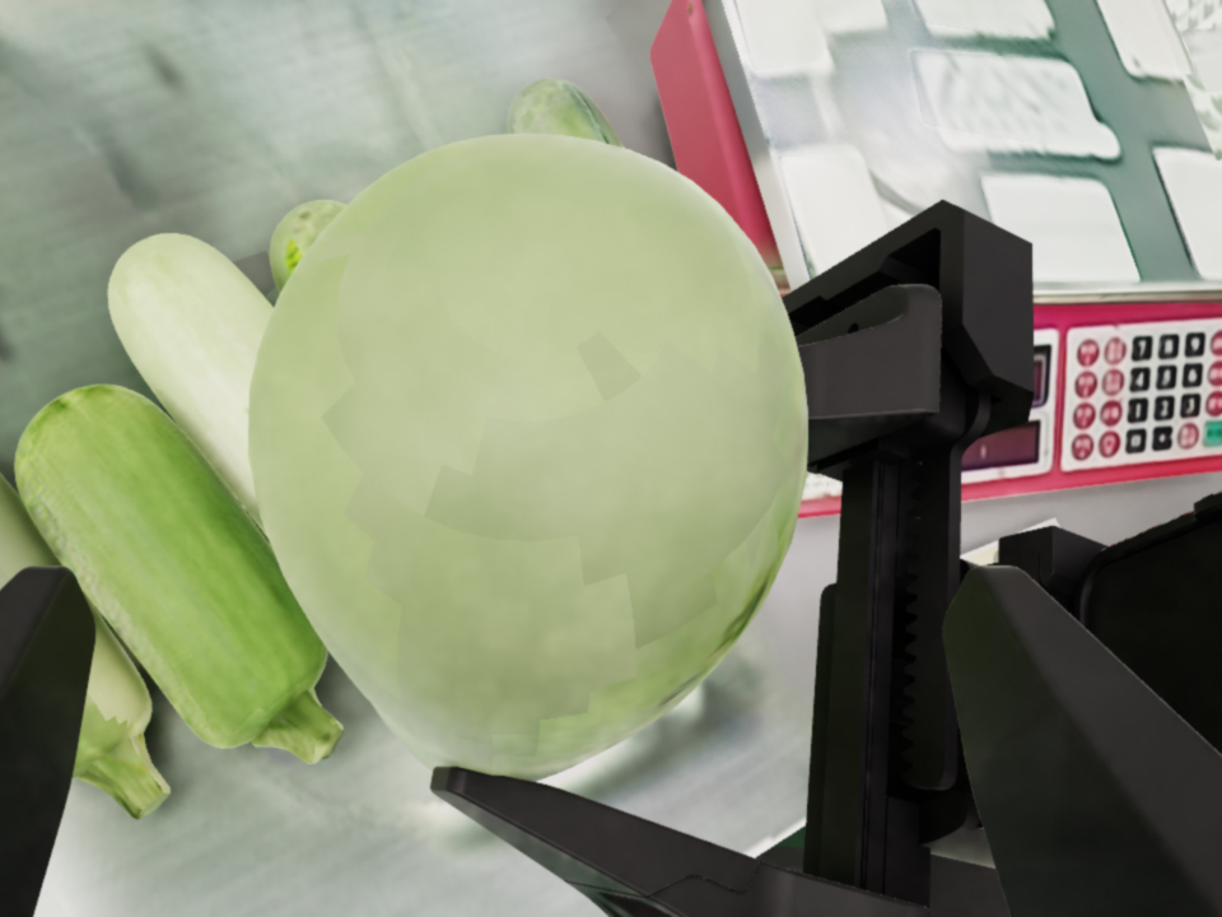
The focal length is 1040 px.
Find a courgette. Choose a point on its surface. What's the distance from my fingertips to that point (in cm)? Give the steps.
Where the fingertips would meet: pixel (520, 598), depth ~ 10.0 cm
Courgette: pixel (196, 545), depth ~ 42.9 cm
Ahead = object depth - fingertip depth = 42.9 - 10.0 = 32.9 cm
Right of the fingertips ~ -12.7 cm
Down from the fingertips ~ 2.3 cm
Straight-line distance = sqrt(ahead**2 + right**2 + down**2) = sqrt(32.9**2 + (-12.7)**2 + 2.3**2) = 35.3 cm
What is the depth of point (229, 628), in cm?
42.3
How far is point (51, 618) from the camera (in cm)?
9.2
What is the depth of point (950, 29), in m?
0.56
